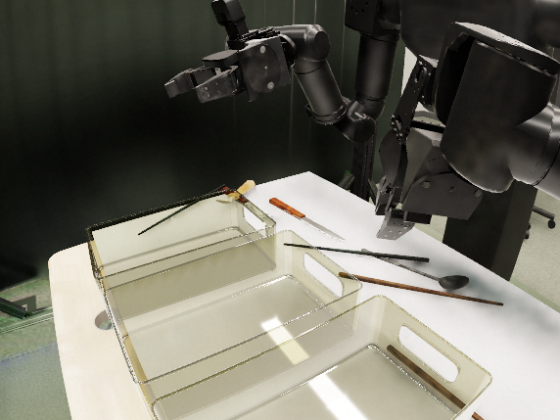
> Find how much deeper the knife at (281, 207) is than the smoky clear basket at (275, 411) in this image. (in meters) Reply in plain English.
My estimate is 0.401 m.
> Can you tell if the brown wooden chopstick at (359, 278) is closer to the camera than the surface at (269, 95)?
Yes
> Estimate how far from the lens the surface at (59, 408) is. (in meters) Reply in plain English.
I'd say 0.921 m.
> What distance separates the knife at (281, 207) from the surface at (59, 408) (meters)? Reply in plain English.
About 0.935 m, straight-line.
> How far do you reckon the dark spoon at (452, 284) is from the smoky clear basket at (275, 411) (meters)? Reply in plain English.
I get 0.326 m.
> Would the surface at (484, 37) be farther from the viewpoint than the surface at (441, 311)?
No
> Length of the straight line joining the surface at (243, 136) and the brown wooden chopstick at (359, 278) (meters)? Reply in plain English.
Best guess: 1.431 m.
